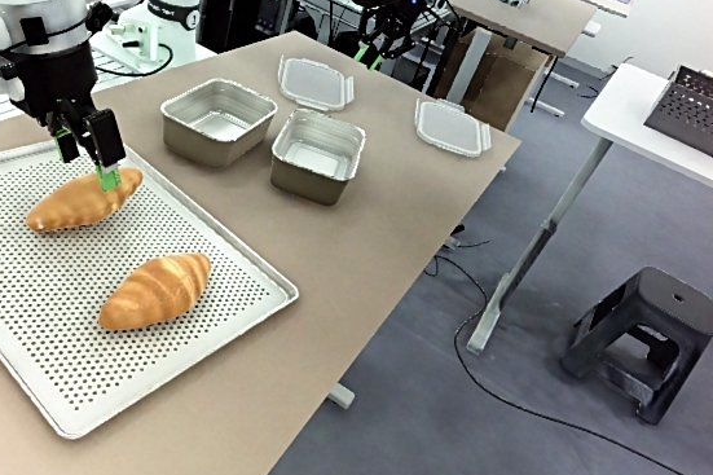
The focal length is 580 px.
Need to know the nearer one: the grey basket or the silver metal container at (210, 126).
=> The silver metal container, it seems.
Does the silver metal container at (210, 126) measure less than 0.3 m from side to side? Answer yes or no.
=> yes
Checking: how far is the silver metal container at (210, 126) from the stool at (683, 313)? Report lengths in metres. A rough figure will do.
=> I get 1.7 m.
